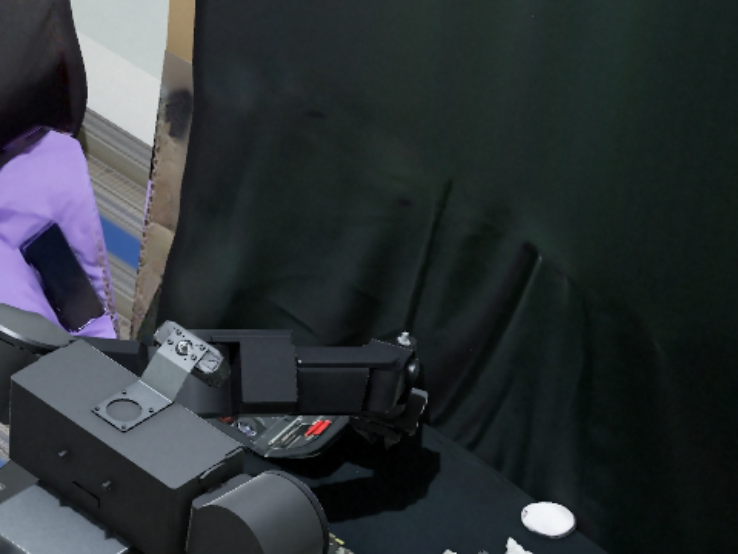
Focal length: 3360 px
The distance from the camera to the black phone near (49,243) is 5.1m.
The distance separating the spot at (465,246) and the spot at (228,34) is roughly 0.4m.
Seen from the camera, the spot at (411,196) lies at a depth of 4.4m.
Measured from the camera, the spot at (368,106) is 4.4m away.
